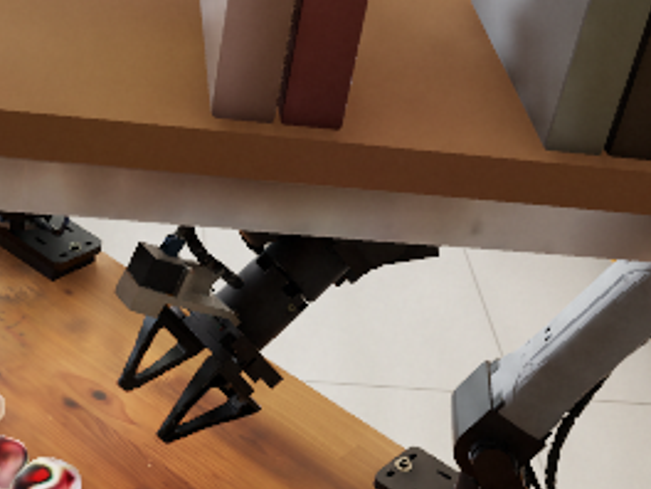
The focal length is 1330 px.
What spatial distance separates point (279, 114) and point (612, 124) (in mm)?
135

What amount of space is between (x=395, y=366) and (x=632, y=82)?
212.4 centimetres

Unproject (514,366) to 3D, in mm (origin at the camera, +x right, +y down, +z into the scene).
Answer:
(155, 100, 1091)

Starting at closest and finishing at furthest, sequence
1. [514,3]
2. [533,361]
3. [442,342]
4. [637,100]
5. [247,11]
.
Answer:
1. [247,11]
2. [637,100]
3. [514,3]
4. [533,361]
5. [442,342]

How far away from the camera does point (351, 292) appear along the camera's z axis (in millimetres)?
2817

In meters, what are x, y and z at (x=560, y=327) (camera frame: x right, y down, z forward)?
(0.188, 0.066, 1.063)

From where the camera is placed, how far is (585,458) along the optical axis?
2.497 meters

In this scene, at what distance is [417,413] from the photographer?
2.518 meters

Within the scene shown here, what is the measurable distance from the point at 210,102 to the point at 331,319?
7.271ft

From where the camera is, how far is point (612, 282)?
3.397ft

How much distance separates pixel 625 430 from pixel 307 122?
219.1 centimetres

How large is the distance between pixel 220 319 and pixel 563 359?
0.276 meters

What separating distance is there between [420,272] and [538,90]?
2385 millimetres

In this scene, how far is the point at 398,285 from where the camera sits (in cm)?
287.2

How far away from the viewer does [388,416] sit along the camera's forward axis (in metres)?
2.496

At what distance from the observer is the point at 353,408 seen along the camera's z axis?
2.496 m

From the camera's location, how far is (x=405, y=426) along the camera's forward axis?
2481 millimetres

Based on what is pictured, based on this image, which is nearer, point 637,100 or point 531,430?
point 637,100

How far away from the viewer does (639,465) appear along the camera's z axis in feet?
8.226

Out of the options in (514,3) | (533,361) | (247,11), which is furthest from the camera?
(533,361)

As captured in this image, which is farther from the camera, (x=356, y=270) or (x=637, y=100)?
(x=356, y=270)

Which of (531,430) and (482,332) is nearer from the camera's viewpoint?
(531,430)

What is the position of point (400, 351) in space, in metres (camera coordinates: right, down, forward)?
(0.151, 0.216, 2.672)
